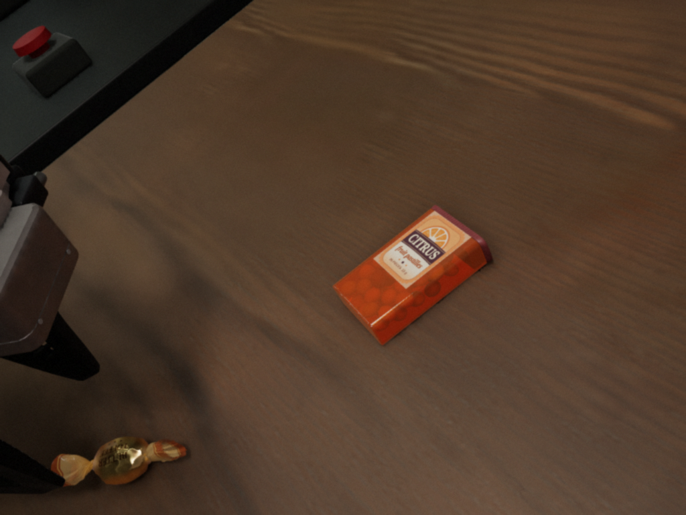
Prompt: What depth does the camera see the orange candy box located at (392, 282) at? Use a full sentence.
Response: Seen from the camera, the orange candy box located at (392, 282) lies at a depth of 29.1 cm.

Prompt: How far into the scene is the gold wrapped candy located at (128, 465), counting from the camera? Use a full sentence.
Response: The distance between the lens and the gold wrapped candy located at (128, 465) is 28.9 cm.

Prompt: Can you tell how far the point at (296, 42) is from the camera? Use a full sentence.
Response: Relative to the camera, the point at (296, 42) sits at a depth of 52.9 cm.

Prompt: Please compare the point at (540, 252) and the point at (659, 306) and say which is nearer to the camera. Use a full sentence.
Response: Between the point at (540, 252) and the point at (659, 306), the one closer to the camera is the point at (659, 306).

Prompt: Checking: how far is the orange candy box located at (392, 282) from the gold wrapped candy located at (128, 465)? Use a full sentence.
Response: The Euclidean distance from the orange candy box located at (392, 282) to the gold wrapped candy located at (128, 465) measures 14.0 cm.

